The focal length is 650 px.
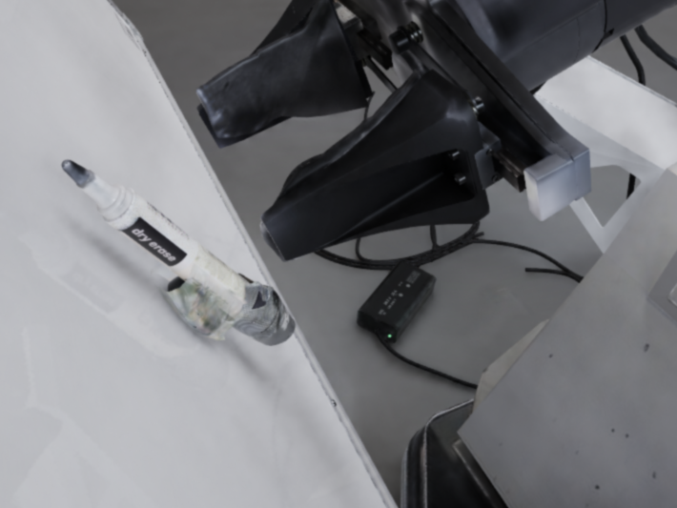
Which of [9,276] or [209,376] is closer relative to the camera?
[9,276]

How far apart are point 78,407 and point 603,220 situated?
1.622 meters

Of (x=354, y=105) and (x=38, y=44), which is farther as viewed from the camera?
(x=38, y=44)

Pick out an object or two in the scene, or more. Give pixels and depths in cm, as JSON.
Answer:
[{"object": "charger", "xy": [413, 281], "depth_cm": 135.4}, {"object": "whiteboard marker", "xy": [220, 308], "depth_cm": 26.5}]

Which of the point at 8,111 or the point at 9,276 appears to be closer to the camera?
the point at 9,276

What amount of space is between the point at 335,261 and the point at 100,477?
1305mm

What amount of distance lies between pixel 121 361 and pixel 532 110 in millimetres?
142

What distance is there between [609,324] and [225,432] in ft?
1.959

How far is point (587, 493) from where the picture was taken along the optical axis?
0.765m

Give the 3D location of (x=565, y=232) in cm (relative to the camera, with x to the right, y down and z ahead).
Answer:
(54.2, -5.4, 156.8)

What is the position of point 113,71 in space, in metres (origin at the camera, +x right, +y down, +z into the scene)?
(-0.169, -0.137, 0.481)

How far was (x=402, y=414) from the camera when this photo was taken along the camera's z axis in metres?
1.179

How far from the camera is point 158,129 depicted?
494 millimetres

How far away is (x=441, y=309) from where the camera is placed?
1.367 m

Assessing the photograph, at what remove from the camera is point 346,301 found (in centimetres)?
136.9

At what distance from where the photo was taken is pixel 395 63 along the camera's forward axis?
0.808 ft

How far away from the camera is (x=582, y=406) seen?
76.1 centimetres

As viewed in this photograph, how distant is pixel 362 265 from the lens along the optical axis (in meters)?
1.438
